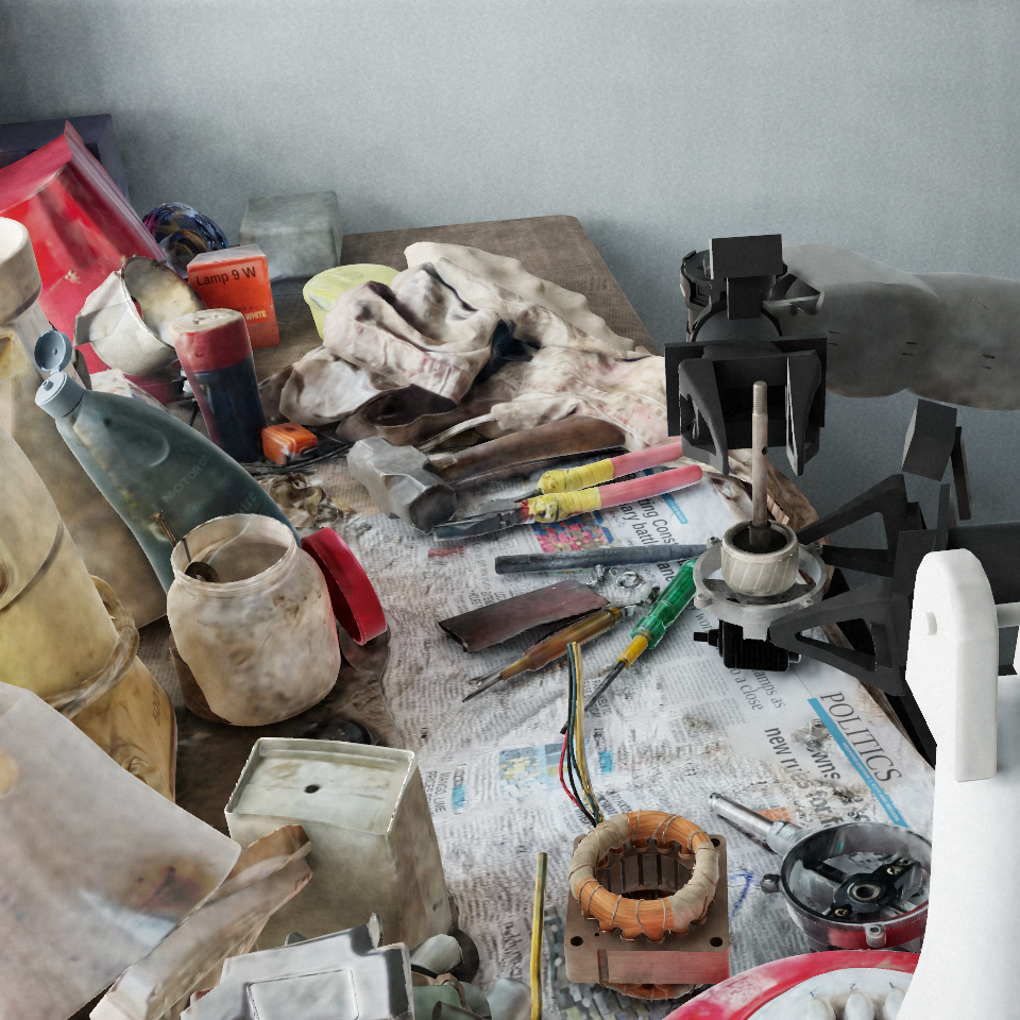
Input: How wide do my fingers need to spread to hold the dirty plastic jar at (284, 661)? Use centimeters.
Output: 9.5 cm
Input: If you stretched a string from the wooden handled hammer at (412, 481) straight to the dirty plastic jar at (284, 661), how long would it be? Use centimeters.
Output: 22.6 cm
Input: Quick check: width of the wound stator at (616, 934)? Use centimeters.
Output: 7.4 cm
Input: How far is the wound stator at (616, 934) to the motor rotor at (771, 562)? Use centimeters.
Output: 26.0 cm
